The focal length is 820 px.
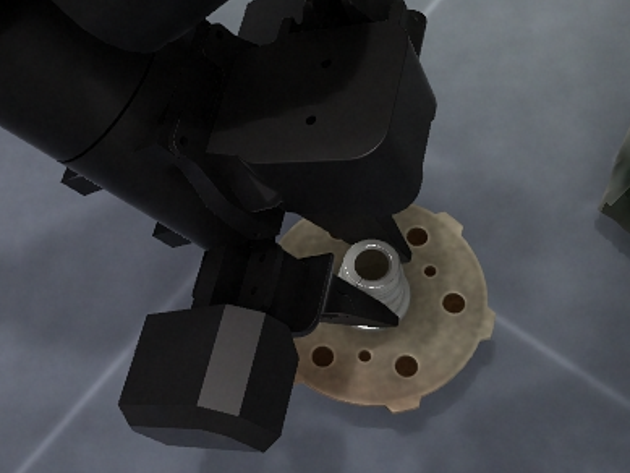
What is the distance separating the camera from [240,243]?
28.0 cm

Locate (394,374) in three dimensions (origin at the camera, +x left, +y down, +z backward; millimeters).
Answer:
(-32, 58, -345)

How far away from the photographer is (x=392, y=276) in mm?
329

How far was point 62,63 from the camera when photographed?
222 millimetres

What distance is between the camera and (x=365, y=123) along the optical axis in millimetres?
226

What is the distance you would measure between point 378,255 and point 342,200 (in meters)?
0.100

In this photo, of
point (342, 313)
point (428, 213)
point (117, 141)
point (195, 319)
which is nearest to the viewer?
point (117, 141)

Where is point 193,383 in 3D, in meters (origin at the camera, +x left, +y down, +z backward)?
(0.037, 0.045, -0.247)

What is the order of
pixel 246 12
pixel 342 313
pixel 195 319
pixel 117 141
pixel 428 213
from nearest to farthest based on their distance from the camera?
pixel 117 141, pixel 195 319, pixel 342 313, pixel 246 12, pixel 428 213

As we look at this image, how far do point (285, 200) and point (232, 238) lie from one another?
36 mm

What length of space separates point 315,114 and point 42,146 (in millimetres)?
84

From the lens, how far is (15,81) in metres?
0.220

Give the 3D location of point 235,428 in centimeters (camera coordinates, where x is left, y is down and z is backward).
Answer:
(2.4, 5.7, -24.2)

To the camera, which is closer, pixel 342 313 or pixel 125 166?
pixel 125 166

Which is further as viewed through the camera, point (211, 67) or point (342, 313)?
point (342, 313)

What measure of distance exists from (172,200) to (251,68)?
0.048 metres

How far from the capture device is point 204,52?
251mm

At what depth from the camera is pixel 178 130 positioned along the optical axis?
0.783ft

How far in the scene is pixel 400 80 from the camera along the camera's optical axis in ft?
0.752

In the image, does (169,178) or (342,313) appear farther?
(342,313)

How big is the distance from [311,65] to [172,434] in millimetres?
126

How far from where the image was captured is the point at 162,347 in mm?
267
